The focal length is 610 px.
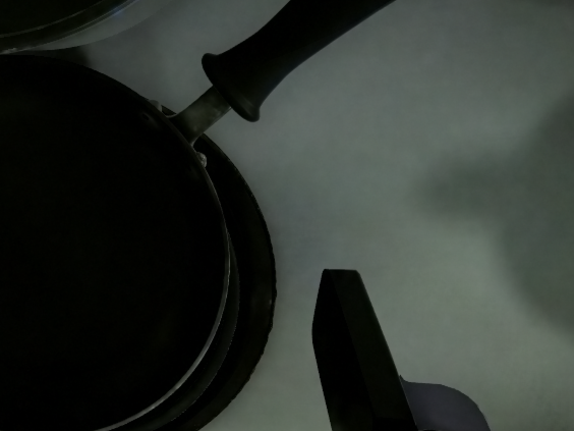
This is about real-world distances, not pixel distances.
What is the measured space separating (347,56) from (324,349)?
23.6cm

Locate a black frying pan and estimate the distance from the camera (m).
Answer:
(67, 280), 0.324 m

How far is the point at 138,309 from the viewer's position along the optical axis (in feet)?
1.09

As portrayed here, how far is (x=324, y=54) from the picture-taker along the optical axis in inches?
12.98

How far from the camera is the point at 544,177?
35.9 cm

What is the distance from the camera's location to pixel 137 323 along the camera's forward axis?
33.5cm

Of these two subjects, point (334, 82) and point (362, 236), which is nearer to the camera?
point (334, 82)

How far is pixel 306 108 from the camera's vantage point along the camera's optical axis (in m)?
0.34

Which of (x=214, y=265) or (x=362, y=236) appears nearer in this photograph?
(x=214, y=265)

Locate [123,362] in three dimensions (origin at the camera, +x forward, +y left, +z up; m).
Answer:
(0.335, 0.094, -0.084)

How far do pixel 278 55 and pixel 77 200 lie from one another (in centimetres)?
13.4

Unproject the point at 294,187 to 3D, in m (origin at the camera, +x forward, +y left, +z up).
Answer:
(0.345, -0.002, 0.015)

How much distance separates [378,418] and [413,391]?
1.1cm

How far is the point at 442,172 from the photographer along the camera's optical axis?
0.35 metres

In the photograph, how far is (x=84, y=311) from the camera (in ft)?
1.08

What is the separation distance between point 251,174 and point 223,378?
0.408ft

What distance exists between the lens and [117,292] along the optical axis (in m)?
0.33
